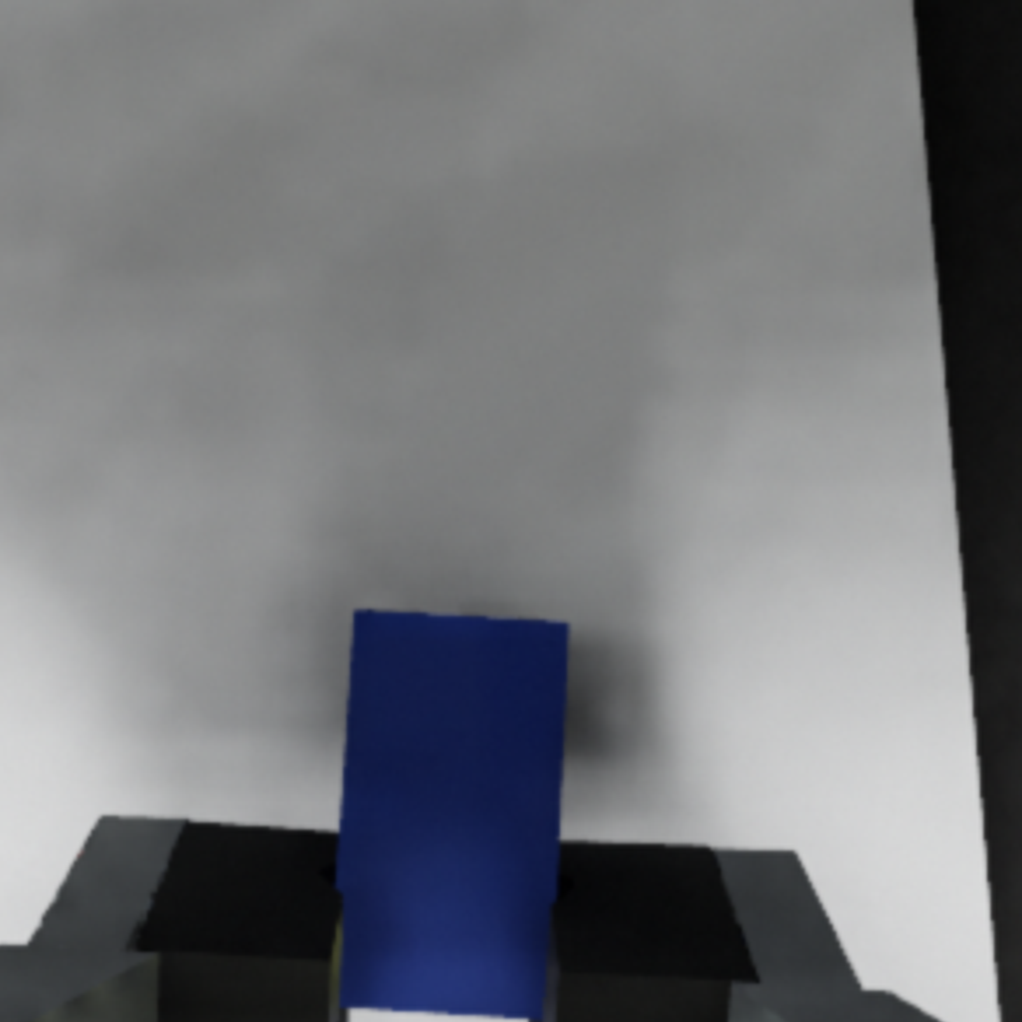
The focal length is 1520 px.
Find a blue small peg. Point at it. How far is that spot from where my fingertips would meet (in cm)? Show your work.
Where the fingertips would meet: at (442, 937), depth ≈ 9.1 cm
Blue small peg: at (411, 771), depth ≈ 8.1 cm
Forward = object depth - fingertip depth = 8.1 - 9.1 = -1.0 cm
Right of the fingertips ≈ -0.2 cm
Down from the fingertips ≈ -1.3 cm
Total distance = sqrt(forward^2 + right^2 + down^2) = sqrt((-1.0)^2 + (-0.2)^2 + (-1.3)^2) = 1.7 cm
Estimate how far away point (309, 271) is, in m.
0.11
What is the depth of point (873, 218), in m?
0.11
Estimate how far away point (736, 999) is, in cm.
7.1
